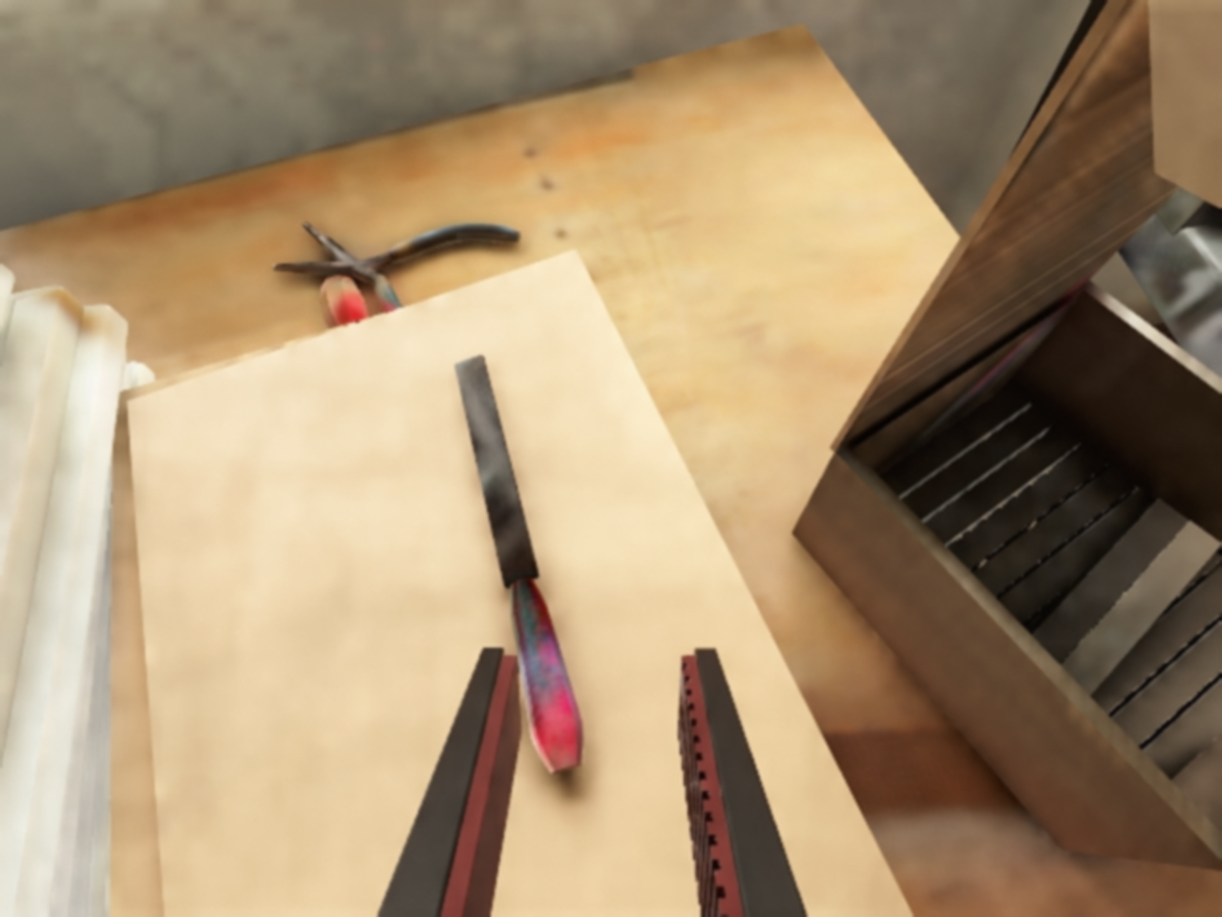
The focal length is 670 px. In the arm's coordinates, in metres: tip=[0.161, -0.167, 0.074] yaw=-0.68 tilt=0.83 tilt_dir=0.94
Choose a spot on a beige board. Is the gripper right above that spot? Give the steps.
Beige board: at (140, 885)
Spot straight below the gripper: (616, 729)
Offset right in the image: about -0.146 m
Offset up in the image: about -0.044 m
Image right, in the arm's axes = (cos(yaw), sin(yaw)) = (cos(-0.68), sin(-0.68)) = (0.778, -0.629)
Image up, in the arm's axes = (-sin(yaw), cos(yaw)) = (0.629, 0.778)
Move = offset right * image right + offset up * image up = -0.146 * (0.778, -0.629) + (-0.044) * (0.629, 0.778) = (-0.141, 0.058) m
Target = tip + move = (0.161, -0.167) + (-0.141, 0.058) = (0.020, -0.109) m
Distance to move = sqrt((-0.141)^2 + 0.058^2) = 0.152 m
Lined up (within 0.02 m)? 0.152 >= 0.02, so no
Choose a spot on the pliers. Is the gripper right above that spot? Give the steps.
Pliers: at (382, 285)
Spot straight below the gripper: (616, 729)
Offset right in the image: about -0.142 m
Offset up in the image: about 0.253 m
Image right, in the arm's axes = (cos(yaw), sin(yaw)) = (cos(-0.68), sin(-0.68)) = (0.778, -0.629)
Image up, in the arm's axes = (-sin(yaw), cos(yaw)) = (0.629, 0.778)
Move = offset right * image right + offset up * image up = -0.142 * (0.778, -0.629) + 0.253 * (0.629, 0.778) = (0.049, 0.286) m
Target = tip + move = (0.161, -0.167) + (0.049, 0.286) = (0.210, 0.119) m
Distance to move = sqrt(0.049^2 + 0.286^2) = 0.290 m
Lined up (within 0.02 m)? 0.290 >= 0.02, so no
